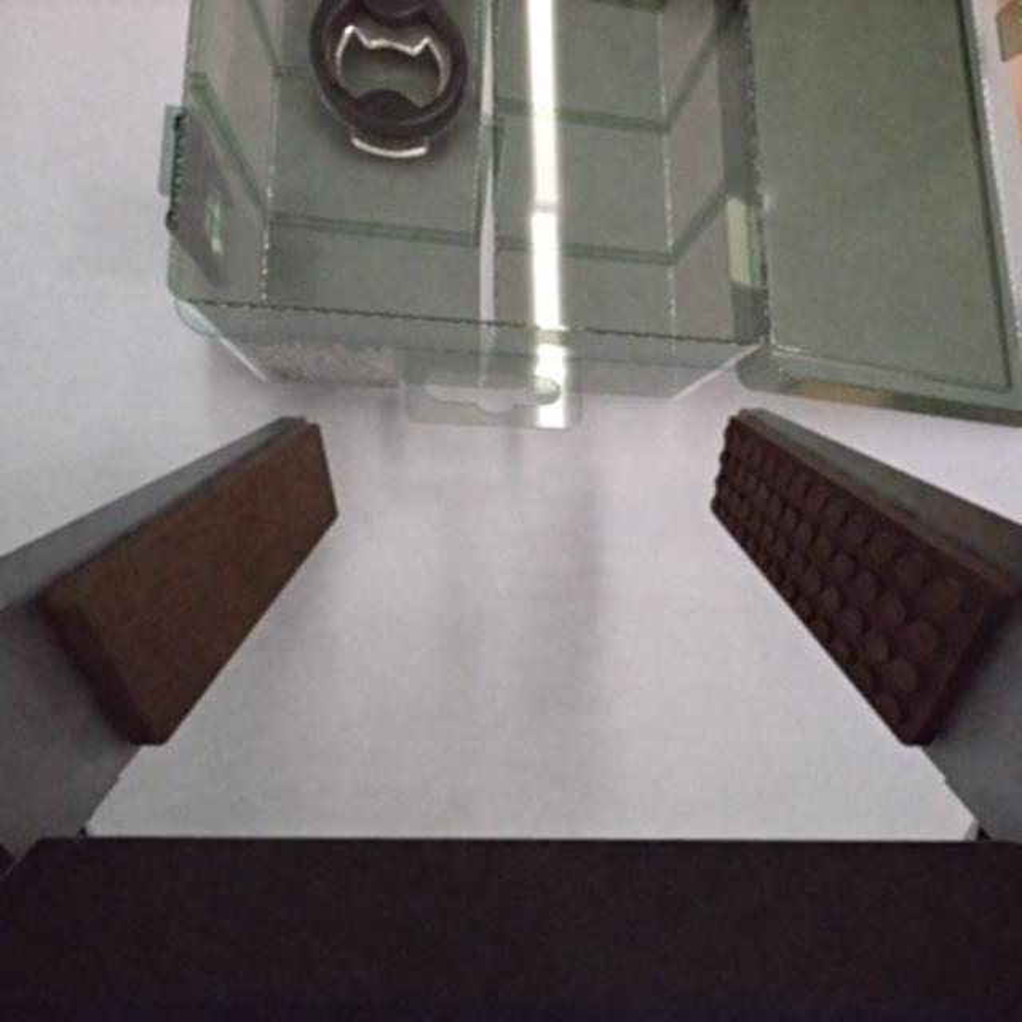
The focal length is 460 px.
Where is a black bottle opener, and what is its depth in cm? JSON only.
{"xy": [336, 21], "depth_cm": 13.4}
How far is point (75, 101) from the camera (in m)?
0.13
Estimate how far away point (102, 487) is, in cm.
12.1
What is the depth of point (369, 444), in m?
0.13
